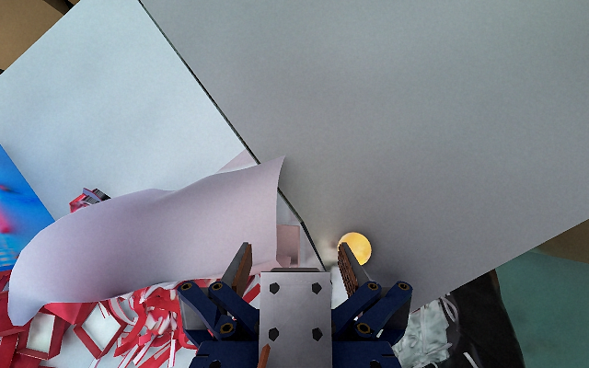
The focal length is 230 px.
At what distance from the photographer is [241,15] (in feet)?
1.762

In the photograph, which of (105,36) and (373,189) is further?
(105,36)

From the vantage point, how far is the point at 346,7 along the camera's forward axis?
1.606ft

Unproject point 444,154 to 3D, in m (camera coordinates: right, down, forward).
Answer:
(0.277, -0.055, 0.417)

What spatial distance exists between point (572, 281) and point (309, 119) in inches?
53.21

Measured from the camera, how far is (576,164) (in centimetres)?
37.8

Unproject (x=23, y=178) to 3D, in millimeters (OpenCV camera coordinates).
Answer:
(-717, -13, 595)

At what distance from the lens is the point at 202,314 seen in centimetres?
11.5

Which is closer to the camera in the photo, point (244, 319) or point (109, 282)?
point (244, 319)

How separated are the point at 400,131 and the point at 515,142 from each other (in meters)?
0.191

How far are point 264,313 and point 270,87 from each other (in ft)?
1.616

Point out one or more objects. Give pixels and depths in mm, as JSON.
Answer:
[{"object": "pale curled sheet", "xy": [155, 248], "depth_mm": 366}, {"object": "red box lid", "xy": [109, 332], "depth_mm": 496}]

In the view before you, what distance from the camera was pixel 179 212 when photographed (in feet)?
1.259

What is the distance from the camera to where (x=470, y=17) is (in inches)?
17.27

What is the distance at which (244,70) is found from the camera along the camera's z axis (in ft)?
1.697

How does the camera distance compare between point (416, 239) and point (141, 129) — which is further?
point (141, 129)

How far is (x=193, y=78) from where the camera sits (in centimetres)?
54.0

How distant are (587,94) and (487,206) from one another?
256mm
